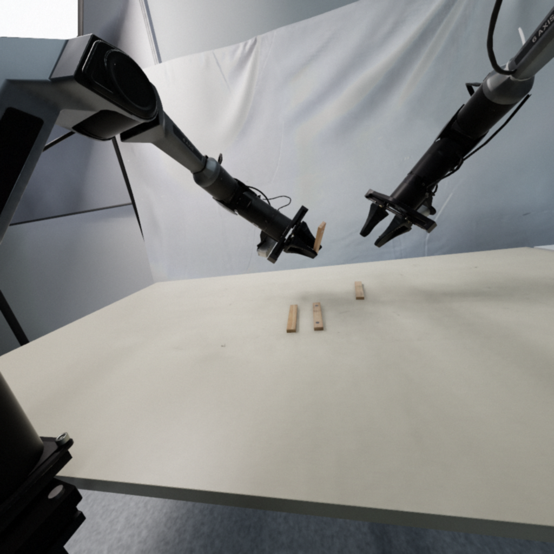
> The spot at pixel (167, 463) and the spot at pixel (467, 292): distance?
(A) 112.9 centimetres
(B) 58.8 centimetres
B
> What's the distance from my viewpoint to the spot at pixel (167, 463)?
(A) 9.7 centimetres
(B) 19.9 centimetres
B
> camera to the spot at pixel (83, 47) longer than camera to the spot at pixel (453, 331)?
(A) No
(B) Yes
A
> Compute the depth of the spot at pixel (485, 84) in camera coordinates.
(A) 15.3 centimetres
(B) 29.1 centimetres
B
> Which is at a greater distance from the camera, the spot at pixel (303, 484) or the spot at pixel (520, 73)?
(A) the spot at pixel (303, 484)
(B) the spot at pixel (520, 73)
B
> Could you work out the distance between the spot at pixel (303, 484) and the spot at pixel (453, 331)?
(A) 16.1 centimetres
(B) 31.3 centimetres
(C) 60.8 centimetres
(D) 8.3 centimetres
B
